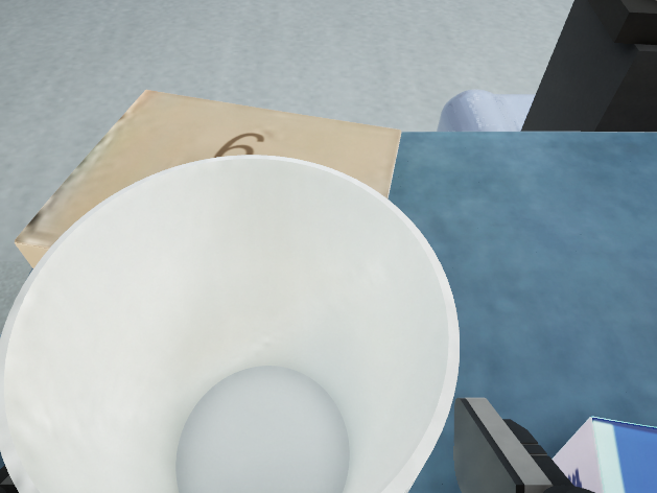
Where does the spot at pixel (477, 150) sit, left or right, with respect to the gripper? right
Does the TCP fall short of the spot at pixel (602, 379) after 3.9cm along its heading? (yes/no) yes
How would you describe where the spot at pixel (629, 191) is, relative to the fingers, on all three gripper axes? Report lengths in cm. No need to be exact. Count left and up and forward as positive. [-18, +6, +14]
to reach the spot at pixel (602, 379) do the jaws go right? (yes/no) yes
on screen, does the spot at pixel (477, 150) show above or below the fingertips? above
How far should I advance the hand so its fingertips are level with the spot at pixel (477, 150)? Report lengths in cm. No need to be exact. 16
